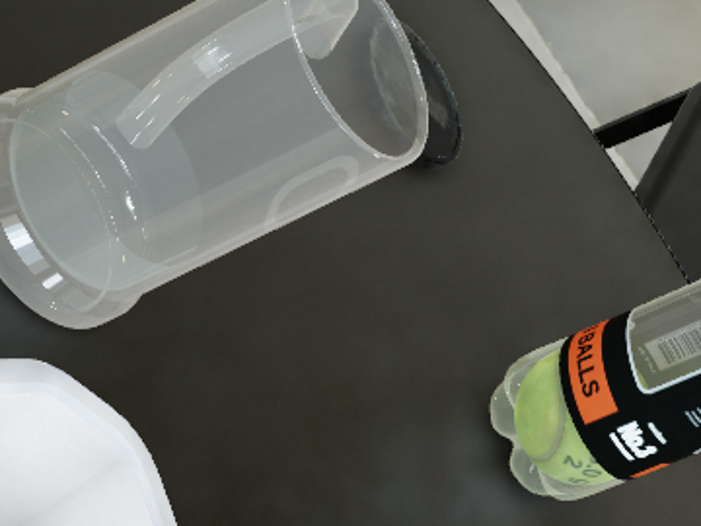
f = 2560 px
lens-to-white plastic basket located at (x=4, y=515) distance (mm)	784
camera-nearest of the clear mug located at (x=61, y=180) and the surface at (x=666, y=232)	clear mug located at (x=61, y=180)
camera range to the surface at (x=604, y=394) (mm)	1168
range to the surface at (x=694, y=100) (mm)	2574
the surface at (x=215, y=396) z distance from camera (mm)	1021
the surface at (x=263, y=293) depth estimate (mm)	1083
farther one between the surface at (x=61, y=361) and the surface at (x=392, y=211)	surface at (x=392, y=211)
